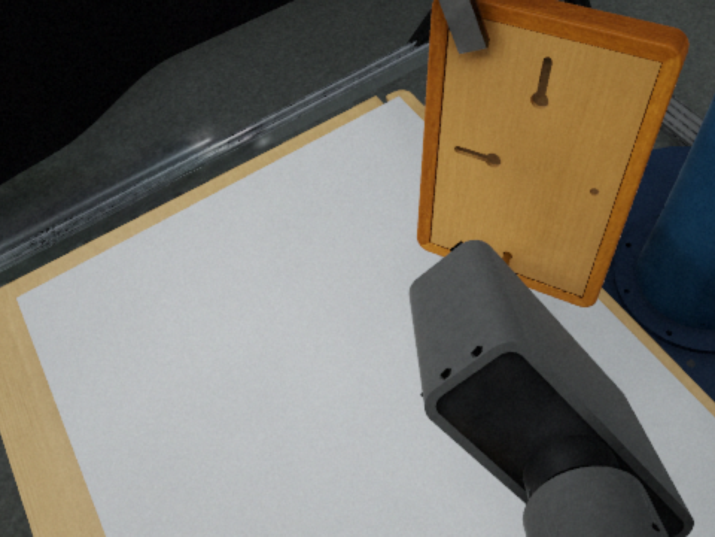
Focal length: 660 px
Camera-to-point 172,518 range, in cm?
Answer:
60.0 centimetres
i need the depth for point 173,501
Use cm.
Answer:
60.8 centimetres
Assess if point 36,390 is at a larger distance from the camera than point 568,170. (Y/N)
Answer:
Y
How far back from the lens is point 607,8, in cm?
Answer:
176.5 centimetres
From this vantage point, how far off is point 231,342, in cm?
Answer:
68.8 centimetres
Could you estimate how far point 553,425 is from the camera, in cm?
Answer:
24.7 centimetres
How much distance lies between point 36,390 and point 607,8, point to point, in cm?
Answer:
168.2 centimetres
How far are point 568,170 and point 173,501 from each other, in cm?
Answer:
46.3 centimetres
